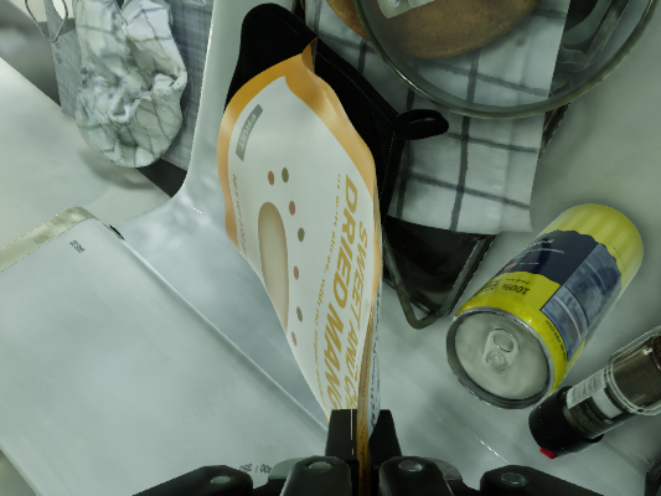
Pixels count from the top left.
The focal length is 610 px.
Query: Say the depth of the surface at (634, 479).
Result: It's 426 mm away.
Query: In terms of distance from the camera, by what margin does the white checkered cloth seen at (140, 99) exceed the can seen at (506, 321)?
Result: Depth difference is 575 mm.
Query: Of the pepper grinder seen at (649, 372) and the surface at (177, 310), which lies nearer to the camera?
Result: The pepper grinder seen at (649, 372) sits closer.
Query: How far away from the viewer does the surface at (424, 192) sit?
Result: Maybe 397 mm.
Query: What's the camera's distance to the surface at (654, 252)?
Result: 359 mm or so.
Query: Which is nearer in depth, the grate seen at (391, 262) or the surface at (616, 252)?
Result: The surface at (616, 252) is nearer the lens.
Query: need distance the surface at (210, 148) to the can seen at (506, 321)
Result: 377 mm or so.
Query: Looking at this photo, what's the depth of the surface at (210, 148)?
Result: 570 mm.
